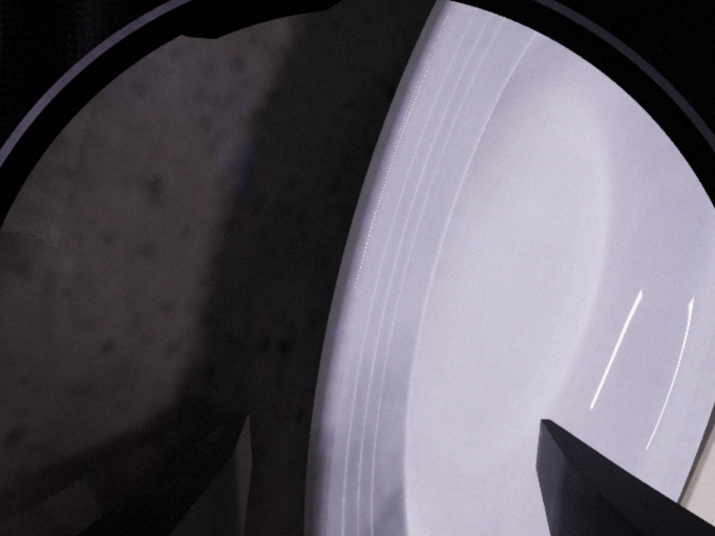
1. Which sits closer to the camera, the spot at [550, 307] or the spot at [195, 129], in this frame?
spot at [195, 129]
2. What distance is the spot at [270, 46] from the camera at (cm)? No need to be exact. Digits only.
11
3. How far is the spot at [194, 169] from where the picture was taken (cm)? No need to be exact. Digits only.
11
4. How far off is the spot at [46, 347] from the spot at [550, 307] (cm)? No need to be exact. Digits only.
14
